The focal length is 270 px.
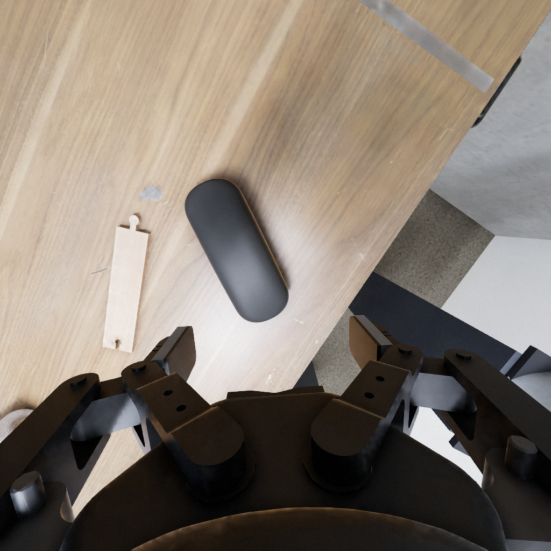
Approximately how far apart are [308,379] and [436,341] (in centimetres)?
70.1

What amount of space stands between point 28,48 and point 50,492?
15.49 inches

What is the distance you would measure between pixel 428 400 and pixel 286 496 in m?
0.070

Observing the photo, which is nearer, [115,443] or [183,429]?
[183,429]

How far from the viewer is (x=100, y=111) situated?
27.9cm

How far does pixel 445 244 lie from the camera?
118.9 cm

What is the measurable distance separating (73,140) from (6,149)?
73 mm

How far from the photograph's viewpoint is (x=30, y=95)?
275 mm

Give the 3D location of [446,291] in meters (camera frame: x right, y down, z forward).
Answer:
(0.792, 0.076, 1.237)

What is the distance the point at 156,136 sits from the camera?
28.5cm

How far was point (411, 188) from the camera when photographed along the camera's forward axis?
29.9 cm

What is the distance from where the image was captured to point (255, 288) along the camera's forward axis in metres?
0.280

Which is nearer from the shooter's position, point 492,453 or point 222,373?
point 492,453

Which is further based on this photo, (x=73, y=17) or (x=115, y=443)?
(x=115, y=443)

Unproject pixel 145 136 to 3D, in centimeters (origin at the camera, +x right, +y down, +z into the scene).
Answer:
(-13.9, -14.8, 28.5)

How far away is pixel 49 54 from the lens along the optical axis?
0.267m

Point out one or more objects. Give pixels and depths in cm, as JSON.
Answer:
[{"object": "glasses case", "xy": [224, 231], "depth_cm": 26.7}]

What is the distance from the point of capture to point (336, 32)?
0.872ft
